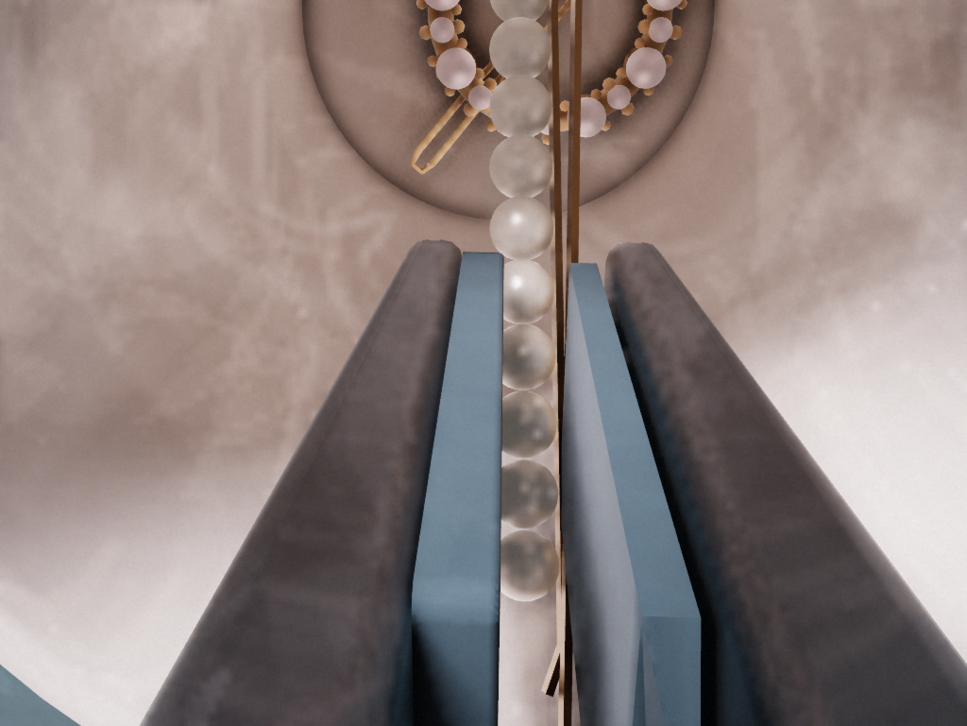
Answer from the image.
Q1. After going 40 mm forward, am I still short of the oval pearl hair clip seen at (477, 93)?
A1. yes

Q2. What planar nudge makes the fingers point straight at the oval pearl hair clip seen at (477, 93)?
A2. 6 mm to the left and 12 mm up

